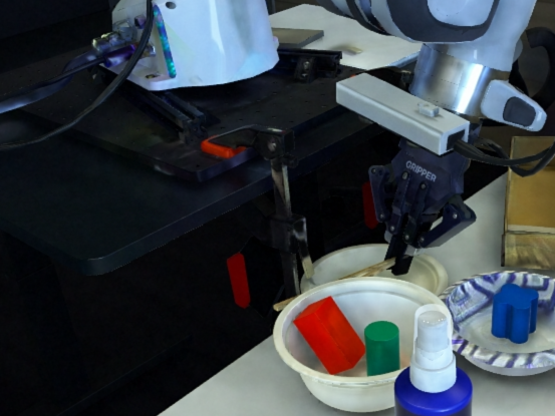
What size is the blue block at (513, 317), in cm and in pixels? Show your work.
Actual size ≈ 5.4 cm
Edge pixels: (512, 341), (516, 284)
Apparent size = √((516 − 512)² + (341 − 284)²) = 57 px
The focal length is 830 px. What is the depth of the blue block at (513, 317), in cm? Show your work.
Depth = focal length × actual size / apparent size = 830 × 5.4 / 57 = 78.6 cm
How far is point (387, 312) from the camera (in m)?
0.773
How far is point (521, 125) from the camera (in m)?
0.777
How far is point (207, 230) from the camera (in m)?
2.591
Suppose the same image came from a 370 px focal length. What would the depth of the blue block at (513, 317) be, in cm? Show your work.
Depth = focal length × actual size / apparent size = 370 × 5.4 / 57 = 35.1 cm
